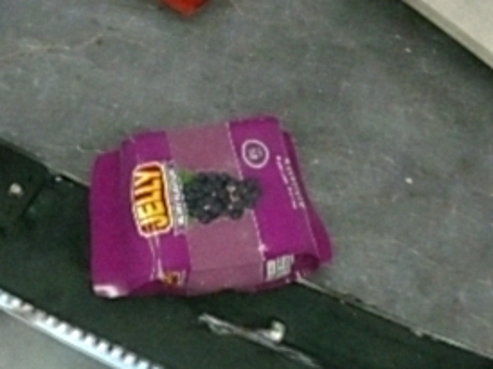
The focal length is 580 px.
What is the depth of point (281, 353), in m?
0.428
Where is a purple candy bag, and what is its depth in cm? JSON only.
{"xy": [265, 229], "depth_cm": 43.2}
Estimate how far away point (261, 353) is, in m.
0.427
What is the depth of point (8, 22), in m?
0.621
